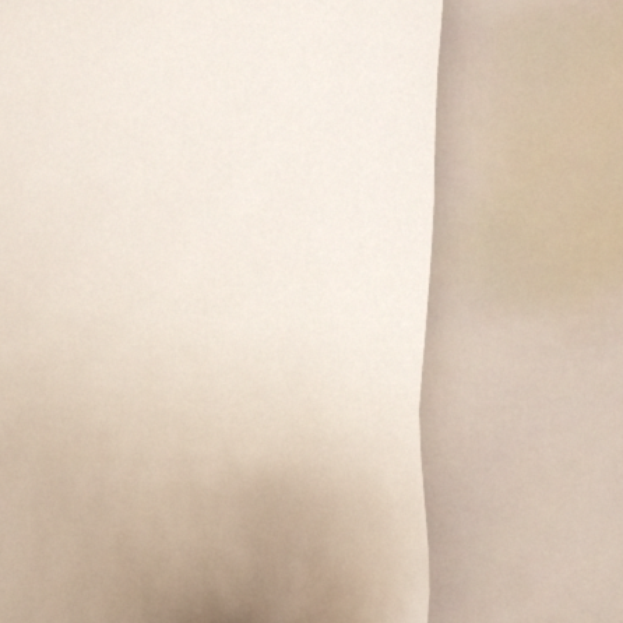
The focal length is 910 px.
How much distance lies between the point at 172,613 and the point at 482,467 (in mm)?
51

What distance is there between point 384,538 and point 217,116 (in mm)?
45

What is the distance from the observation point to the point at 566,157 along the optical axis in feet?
0.358

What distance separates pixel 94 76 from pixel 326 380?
0.036m

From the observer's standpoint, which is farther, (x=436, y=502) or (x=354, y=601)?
(x=436, y=502)

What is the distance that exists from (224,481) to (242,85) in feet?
0.121

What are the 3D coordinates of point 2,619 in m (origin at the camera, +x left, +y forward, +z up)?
(0.028, 0.086, -0.028)

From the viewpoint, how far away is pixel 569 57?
104 millimetres

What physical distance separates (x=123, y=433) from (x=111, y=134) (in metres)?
0.027

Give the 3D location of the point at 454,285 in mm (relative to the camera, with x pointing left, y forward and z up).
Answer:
(-18, 113, 3)

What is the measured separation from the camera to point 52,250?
7.6 cm

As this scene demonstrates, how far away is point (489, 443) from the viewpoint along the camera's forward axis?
123 mm

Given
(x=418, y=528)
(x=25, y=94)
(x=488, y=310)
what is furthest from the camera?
(x=488, y=310)

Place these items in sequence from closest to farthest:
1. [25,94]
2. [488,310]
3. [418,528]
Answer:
[25,94]
[418,528]
[488,310]

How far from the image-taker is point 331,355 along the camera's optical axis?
0.294 feet

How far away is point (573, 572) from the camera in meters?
0.134

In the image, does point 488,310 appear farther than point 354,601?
Yes

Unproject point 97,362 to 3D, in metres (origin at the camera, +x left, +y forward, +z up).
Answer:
(0.019, 0.081, -0.004)

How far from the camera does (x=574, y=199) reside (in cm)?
11.1

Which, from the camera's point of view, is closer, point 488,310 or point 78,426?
point 78,426

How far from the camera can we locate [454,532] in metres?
0.127

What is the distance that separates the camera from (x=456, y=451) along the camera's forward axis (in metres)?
0.122

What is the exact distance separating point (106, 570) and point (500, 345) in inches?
2.21
